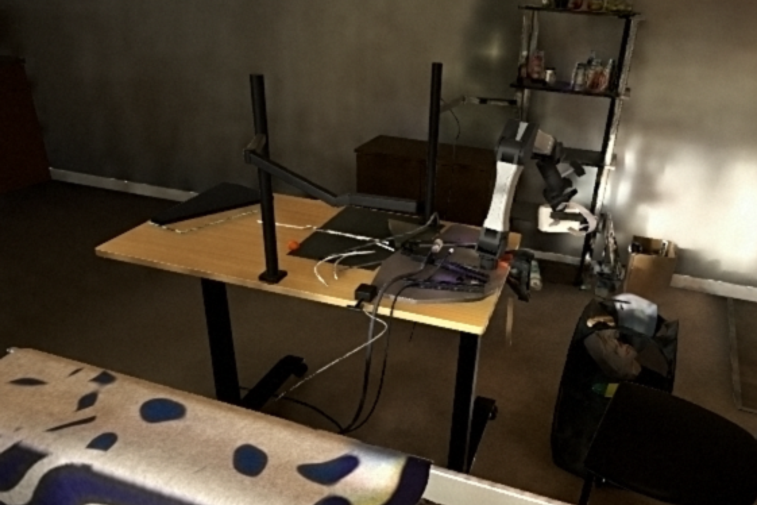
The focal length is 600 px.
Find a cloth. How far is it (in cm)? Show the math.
Position in the image: (644, 317)
Edge pixels: (615, 305), (657, 320)
Apparent span = sqrt((657 - 615)^2 + (320 - 305)^2) = 45 px
True span: about 15.9 cm
Distance from the camera = focal length * true span / apparent span = 600 * 15.9 / 45 = 212.0 cm
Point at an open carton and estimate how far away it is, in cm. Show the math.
Position in the image: (652, 282)
Edge pixels: (626, 265), (673, 274)
Apparent span = sqrt((673 - 626)^2 + (274 - 265)^2) = 48 px
True span: about 26.4 cm
Distance from the camera = focal length * true span / apparent span = 600 * 26.4 / 48 = 330.0 cm
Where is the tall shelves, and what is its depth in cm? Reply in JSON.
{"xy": [564, 269], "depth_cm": 373.4}
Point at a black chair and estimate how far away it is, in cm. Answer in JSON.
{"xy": [684, 447], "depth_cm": 169.8}
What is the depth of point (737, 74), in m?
3.11
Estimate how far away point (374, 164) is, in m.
3.48
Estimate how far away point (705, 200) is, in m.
3.43
